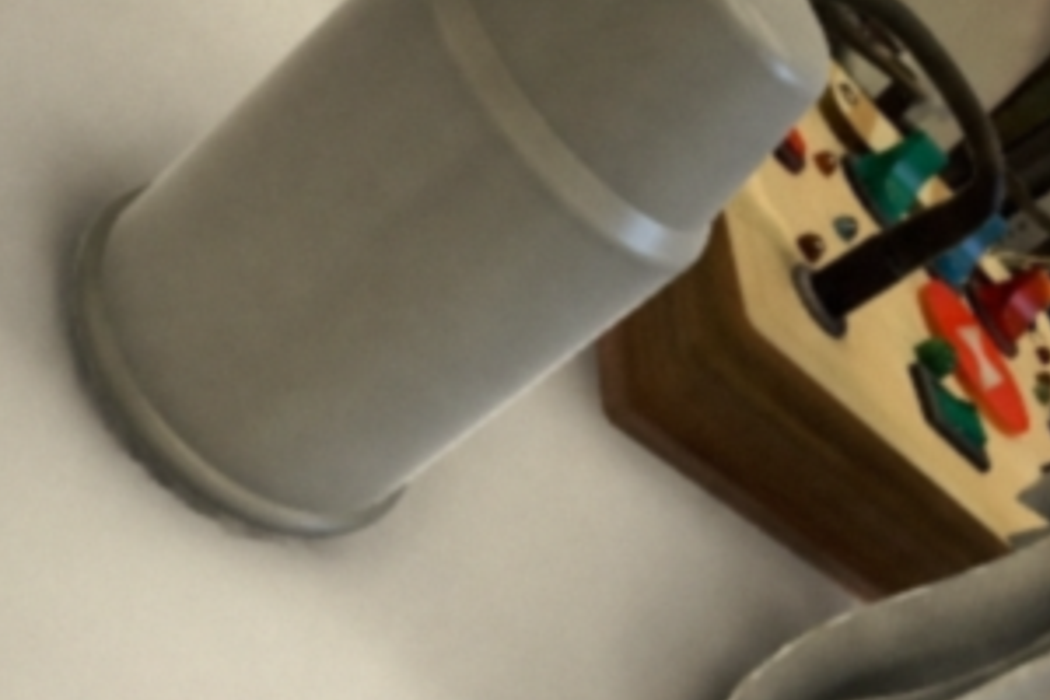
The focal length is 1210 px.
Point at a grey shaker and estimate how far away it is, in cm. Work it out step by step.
Position in the image: (229, 309)
Endpoints: (311, 29), (591, 341)
Span in pixels = sqrt((591 - 311)^2 + (341 - 29)^2) = 419 px
Actual span: about 3.8 cm
Distance = focal length * actual span / span in pixels = 1210 * 3.8 / 419 = 11.0 cm
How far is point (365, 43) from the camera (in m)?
0.103
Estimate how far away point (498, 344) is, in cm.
11.1
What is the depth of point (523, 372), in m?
0.117
